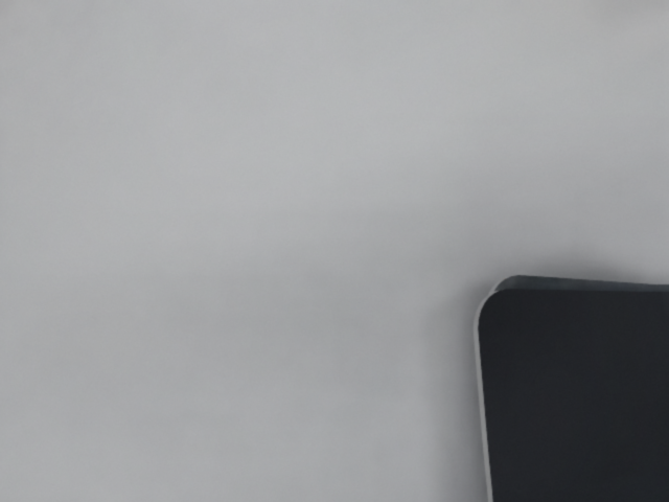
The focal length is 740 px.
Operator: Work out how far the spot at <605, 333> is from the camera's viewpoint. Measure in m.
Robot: 0.201 m
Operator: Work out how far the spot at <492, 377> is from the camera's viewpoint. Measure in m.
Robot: 0.181 m
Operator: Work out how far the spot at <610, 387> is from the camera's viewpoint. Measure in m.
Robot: 0.198 m
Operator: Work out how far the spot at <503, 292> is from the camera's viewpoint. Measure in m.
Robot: 0.187 m
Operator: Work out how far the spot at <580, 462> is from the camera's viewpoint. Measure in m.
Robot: 0.189 m
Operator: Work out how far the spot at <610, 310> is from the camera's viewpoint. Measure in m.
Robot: 0.203 m
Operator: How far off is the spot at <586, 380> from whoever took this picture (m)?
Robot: 0.195 m
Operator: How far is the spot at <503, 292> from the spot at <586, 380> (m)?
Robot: 0.034 m
